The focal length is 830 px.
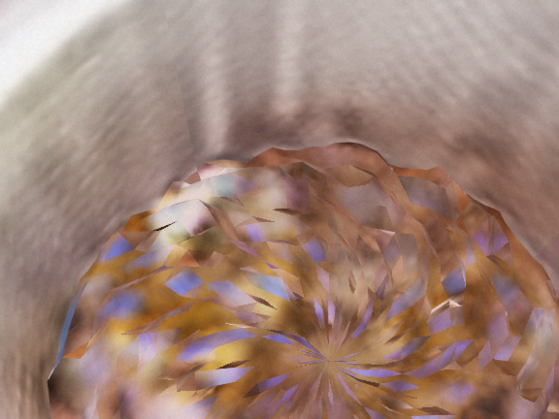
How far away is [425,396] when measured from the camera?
87 millimetres

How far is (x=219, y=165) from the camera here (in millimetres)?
104

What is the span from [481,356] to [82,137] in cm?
4.9

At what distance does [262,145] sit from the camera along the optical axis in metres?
0.105

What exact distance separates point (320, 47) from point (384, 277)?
0.027 m

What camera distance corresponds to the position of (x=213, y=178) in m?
0.100

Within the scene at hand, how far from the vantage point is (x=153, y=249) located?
96mm

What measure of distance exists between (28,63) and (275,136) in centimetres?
3.7

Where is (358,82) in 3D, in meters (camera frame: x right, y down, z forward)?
(0.009, -0.015, 0.097)

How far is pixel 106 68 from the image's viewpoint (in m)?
0.083

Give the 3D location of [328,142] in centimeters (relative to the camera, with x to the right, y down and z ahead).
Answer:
(0.6, -0.9, 10.6)

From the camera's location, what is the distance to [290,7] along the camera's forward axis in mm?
88

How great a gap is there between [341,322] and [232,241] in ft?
0.052

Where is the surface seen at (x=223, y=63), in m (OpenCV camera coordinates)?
(-0.006, -0.016, 0.092)

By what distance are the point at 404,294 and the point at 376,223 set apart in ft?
0.033

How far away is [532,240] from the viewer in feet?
0.328

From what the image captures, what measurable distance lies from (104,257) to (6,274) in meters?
0.018

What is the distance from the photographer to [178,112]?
94mm
